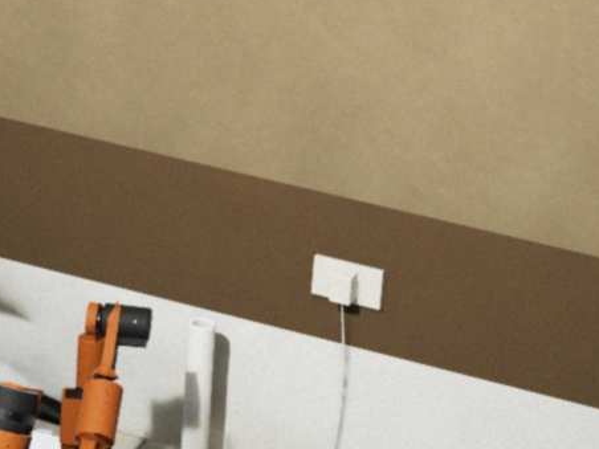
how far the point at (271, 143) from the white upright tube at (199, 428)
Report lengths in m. Straight line: 0.50 m.
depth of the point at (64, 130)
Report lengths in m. 4.46 m or so.
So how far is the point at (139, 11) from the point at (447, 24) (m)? 0.53 m or so.
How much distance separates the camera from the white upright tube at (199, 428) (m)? Close to 4.45 m.
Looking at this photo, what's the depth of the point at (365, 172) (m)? 4.27 m or so.
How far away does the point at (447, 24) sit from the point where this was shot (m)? 4.12 m from the camera.
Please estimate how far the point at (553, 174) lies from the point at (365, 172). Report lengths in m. Straight line: 0.32 m.
